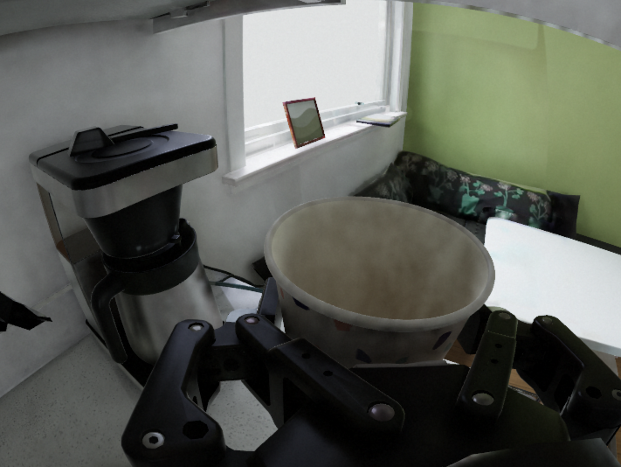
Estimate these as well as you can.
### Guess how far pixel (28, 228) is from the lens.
385 mm

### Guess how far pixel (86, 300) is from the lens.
405 mm

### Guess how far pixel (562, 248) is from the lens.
1147 mm

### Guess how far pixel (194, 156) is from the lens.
316 mm

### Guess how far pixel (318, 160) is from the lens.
1169 mm

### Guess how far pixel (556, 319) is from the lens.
103 mm

